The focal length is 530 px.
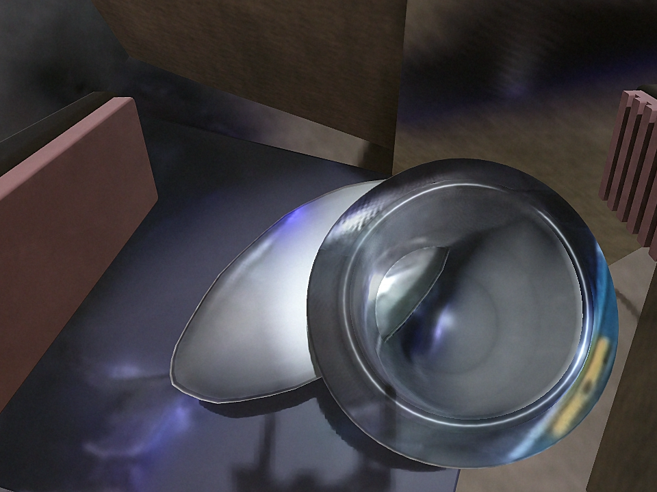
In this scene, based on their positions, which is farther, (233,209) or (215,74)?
(215,74)

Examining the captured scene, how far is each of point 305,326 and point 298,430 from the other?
186mm

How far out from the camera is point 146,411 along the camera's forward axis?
2.109ft

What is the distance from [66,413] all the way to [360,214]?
1.462 feet

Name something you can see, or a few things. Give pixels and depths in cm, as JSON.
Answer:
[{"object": "transparent round bowl", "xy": [471, 281], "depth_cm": 54.6}]

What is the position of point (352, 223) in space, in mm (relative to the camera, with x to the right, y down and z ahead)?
(21, -20, 459)

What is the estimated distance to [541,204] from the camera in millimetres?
442

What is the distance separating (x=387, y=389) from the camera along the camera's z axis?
15.97 inches

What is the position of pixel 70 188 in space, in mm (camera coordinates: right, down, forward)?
(-33, -7, 72)

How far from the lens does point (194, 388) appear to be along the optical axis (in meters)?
0.48

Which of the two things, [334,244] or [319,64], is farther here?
[319,64]

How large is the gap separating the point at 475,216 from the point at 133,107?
1.403 ft

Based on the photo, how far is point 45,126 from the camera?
0.249ft

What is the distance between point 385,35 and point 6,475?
72.9cm

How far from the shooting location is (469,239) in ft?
1.69

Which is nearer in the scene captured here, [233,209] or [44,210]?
[44,210]

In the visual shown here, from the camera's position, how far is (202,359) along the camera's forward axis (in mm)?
488

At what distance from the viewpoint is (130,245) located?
0.70 metres
